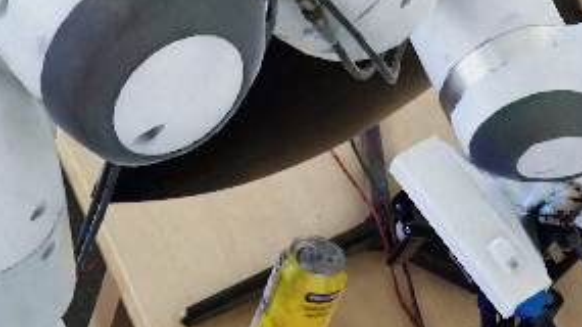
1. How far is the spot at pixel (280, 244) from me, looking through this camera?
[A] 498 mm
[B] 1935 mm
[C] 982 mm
[B] 1935 mm
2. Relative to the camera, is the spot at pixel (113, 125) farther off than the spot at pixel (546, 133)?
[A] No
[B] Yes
[A] No
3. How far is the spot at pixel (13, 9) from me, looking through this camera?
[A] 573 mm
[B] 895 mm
[B] 895 mm
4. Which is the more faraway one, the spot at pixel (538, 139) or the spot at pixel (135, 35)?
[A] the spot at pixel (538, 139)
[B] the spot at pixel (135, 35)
[A] the spot at pixel (538, 139)
